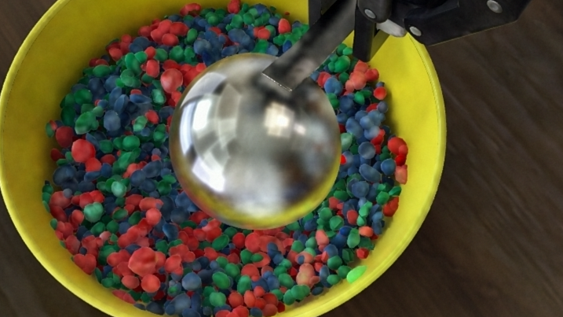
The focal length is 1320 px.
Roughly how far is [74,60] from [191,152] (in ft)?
0.39

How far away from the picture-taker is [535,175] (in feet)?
1.90

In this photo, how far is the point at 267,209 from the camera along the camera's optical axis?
0.46 m

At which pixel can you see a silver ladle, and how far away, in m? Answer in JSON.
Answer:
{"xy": [241, 116], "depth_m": 0.449}

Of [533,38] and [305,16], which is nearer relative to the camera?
[305,16]

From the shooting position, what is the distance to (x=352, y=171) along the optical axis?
0.54 metres

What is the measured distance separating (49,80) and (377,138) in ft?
0.45

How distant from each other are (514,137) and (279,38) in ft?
0.38

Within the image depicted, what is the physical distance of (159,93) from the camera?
1.788 feet

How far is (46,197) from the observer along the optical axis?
0.53m

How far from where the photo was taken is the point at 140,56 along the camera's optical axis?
0.55m

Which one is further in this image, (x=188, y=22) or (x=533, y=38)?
(x=533, y=38)

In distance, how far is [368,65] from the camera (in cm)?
55.8

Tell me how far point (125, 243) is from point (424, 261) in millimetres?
129

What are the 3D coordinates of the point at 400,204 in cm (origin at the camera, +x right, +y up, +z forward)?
(4.7, -1.8, 52.6)

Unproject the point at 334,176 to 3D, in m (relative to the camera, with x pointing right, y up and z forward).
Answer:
(0.019, -0.006, 0.468)

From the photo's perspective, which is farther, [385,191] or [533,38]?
[533,38]

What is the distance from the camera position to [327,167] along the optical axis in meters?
0.46
